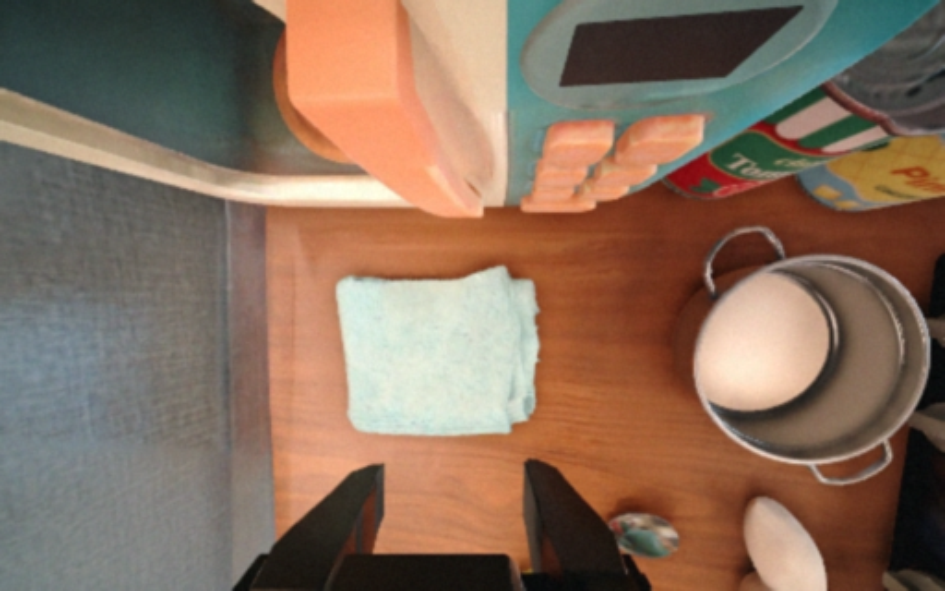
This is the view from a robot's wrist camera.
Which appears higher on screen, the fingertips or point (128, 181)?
Point (128, 181).
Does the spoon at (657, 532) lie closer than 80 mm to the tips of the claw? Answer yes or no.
No.
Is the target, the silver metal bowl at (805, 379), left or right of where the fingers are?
right
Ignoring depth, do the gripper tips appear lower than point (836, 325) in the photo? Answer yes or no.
Yes.
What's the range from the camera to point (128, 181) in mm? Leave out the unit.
179
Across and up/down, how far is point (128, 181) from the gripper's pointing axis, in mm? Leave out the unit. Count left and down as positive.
+208, -141
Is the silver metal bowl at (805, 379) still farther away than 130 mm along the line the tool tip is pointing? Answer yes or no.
No.
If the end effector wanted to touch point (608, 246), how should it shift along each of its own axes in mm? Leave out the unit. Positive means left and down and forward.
-87, -99, +65
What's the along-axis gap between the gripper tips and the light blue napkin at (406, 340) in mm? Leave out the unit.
70
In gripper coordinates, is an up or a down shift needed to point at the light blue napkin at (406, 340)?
up
